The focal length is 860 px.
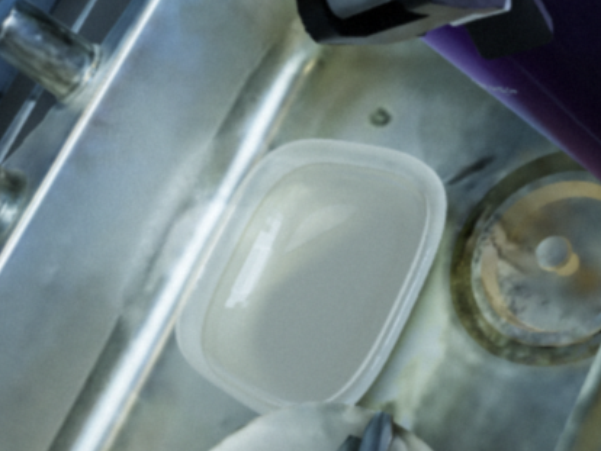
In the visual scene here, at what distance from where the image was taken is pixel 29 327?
517 millimetres

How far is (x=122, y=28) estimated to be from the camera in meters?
0.532

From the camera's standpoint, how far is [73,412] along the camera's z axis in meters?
0.544

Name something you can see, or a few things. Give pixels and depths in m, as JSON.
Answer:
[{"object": "milky lid", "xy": [280, 282], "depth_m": 0.484}]

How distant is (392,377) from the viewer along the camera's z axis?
17.11 inches

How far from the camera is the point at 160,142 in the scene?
1.787ft
